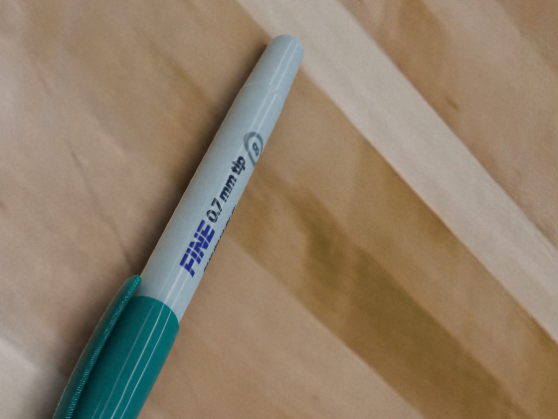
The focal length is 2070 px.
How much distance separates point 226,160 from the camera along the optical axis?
0.41m

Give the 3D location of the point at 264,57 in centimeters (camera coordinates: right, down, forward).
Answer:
(-0.3, -3.2, 44.1)

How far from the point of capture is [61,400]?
1.170ft

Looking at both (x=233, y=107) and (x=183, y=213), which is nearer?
(x=183, y=213)

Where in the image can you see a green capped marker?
(254, 123)

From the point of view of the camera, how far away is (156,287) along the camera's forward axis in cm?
38.1

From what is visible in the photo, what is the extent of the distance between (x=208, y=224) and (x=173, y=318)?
26mm

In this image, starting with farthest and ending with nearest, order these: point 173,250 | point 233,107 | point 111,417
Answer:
1. point 233,107
2. point 173,250
3. point 111,417

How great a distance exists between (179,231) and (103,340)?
35mm

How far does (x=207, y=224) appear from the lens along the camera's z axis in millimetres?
397

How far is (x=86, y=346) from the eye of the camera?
1.203 ft

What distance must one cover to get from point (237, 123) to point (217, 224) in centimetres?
2.9

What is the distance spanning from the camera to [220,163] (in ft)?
1.34

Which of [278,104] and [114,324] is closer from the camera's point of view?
[114,324]

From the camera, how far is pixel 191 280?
1.270 ft

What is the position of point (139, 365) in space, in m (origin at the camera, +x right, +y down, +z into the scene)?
(-0.025, 0.028, 0.366)

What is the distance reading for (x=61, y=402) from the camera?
0.36 metres
